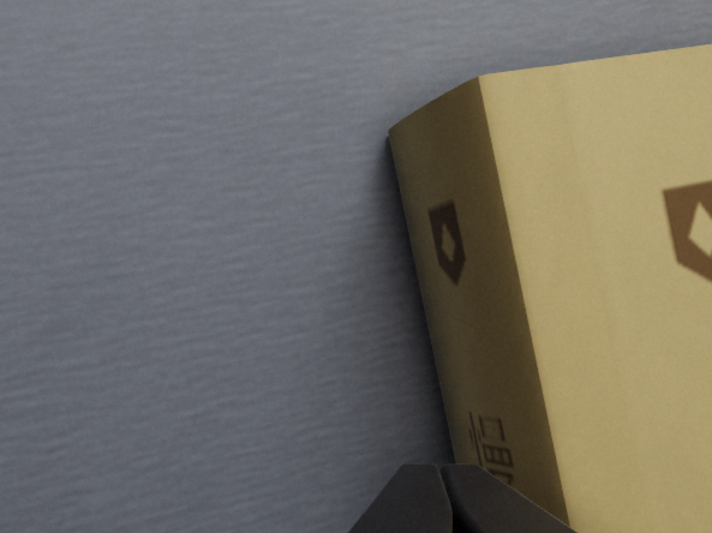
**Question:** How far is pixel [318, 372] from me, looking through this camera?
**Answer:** 13.7 cm

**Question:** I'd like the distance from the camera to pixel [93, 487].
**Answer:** 12.6 cm

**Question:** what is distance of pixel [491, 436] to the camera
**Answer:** 12.6 cm

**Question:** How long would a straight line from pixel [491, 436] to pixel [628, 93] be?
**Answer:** 4.6 cm

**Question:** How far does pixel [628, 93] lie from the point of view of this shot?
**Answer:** 12.0 cm

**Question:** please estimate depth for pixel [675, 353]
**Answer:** 11.9 cm

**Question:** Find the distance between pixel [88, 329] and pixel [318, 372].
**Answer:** 3.2 cm

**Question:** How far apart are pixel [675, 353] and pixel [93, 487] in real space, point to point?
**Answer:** 7.5 cm

